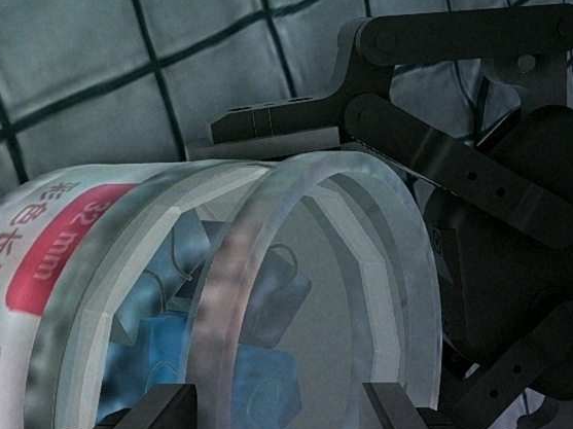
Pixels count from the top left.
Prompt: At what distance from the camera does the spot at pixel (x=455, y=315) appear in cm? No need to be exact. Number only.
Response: 25

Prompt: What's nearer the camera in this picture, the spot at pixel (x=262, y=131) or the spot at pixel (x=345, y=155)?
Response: spot at pixel (x=345, y=155)

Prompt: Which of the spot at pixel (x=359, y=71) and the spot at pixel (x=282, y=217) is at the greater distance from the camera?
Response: spot at pixel (x=359, y=71)

